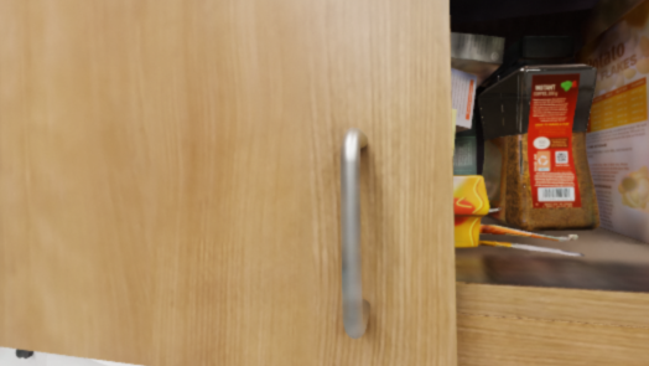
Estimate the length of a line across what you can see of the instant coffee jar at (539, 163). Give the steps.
True span ≈ 18.3 cm
Endpoints: (537, 65), (541, 230)
Apparent span = √((541 - 537)² + (230 - 65)²) = 165 px
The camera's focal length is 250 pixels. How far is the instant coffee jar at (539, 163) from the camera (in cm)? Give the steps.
Depth = focal length · true span / apparent span = 250 · 18.3 / 165 = 27.7 cm
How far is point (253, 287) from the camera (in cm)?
16.0
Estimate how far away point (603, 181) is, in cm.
28.2
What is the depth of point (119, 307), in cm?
17.7
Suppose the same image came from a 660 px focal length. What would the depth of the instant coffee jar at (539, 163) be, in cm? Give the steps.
Depth = focal length · true span / apparent span = 660 · 18.3 / 165 = 73.2 cm
